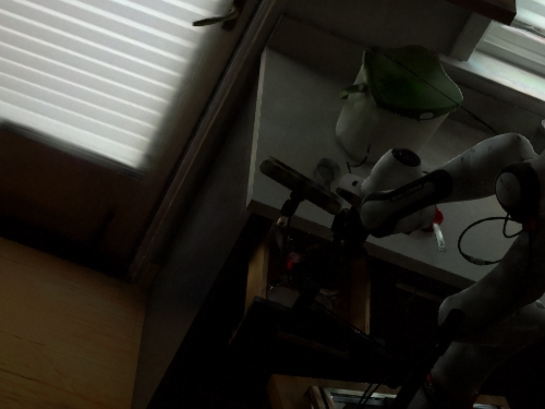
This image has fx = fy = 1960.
In terms of distance to the camera, between the point at x=519, y=337 and the point at x=343, y=31 the larger belongs to the point at x=343, y=31.
As far as I can tell, the red scoop located at x=438, y=236 is 4.67 m from the camera.
The picture puts the point at x=212, y=312 at a depth of 4.79 m.
In camera coordinates, the point at x=371, y=217 has a depth of 4.19 m.
Measured in 3D, the distance from the point at x=33, y=255 to the red scoop located at x=438, y=236 is 1.34 m.
Going straight from the point at x=456, y=149 to the point at x=212, y=312 covers 0.78 m.
Measured point to point, the point at x=41, y=248 and the point at x=343, y=31 are 1.13 m apart.
The camera sees the point at x=41, y=248 at a depth of 5.52 m.
